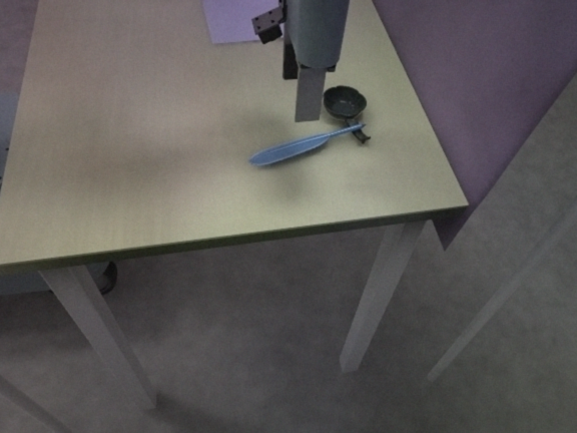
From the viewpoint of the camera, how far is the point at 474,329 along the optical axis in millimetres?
994

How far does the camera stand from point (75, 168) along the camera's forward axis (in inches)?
26.22

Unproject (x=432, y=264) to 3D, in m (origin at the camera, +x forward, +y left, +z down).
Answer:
(1.471, -0.433, 0.143)

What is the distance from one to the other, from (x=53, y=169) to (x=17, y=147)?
0.067 meters

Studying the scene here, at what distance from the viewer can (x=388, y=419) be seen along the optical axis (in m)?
1.204

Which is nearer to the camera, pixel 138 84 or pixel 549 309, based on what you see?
pixel 138 84

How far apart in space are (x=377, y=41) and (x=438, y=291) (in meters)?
0.810

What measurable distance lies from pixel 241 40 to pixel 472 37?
0.386 metres

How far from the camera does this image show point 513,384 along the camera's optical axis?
126.6 centimetres

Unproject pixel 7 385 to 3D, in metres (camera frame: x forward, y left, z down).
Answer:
(0.792, 0.435, 0.262)

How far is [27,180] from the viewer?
0.651 metres

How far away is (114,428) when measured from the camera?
117.2cm

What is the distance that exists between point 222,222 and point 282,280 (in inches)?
32.02

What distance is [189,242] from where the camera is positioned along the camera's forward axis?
61.2 cm

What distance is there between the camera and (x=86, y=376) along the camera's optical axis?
48.81 inches

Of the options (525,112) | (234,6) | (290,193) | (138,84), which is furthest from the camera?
(234,6)

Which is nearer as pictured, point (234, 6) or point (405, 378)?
point (234, 6)
